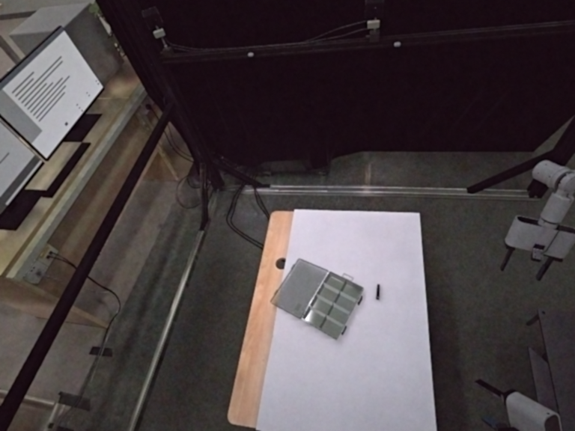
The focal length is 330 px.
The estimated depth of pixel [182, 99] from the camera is 186 centimetres.
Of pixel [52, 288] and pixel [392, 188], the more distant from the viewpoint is pixel [392, 188].
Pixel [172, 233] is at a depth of 233 centimetres.
